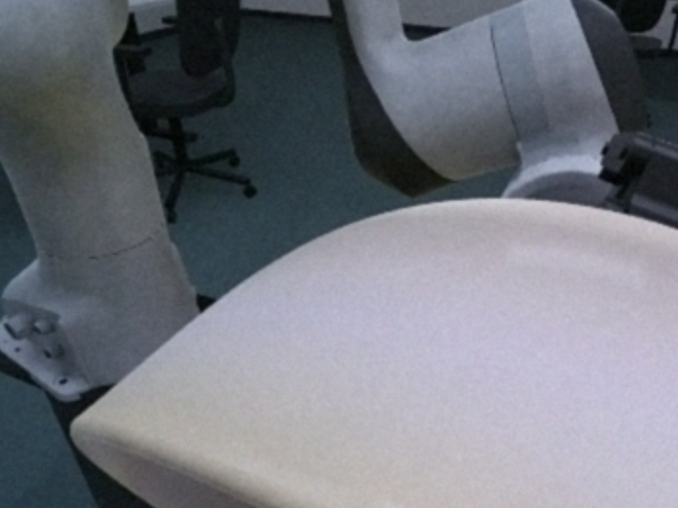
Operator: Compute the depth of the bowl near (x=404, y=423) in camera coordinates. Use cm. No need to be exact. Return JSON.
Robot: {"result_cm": 3}
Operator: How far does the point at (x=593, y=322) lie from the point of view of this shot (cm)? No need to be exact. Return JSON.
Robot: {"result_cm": 4}
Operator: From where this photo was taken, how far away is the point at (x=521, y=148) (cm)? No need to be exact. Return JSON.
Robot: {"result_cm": 31}
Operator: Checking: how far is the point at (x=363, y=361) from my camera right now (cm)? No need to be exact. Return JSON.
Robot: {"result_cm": 4}
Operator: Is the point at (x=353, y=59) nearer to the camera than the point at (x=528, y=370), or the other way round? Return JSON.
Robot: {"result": "point at (x=528, y=370)"}
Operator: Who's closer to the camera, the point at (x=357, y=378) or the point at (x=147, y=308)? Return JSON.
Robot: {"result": "point at (x=357, y=378)"}
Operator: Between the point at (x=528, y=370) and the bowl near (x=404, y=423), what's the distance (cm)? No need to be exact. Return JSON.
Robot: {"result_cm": 1}
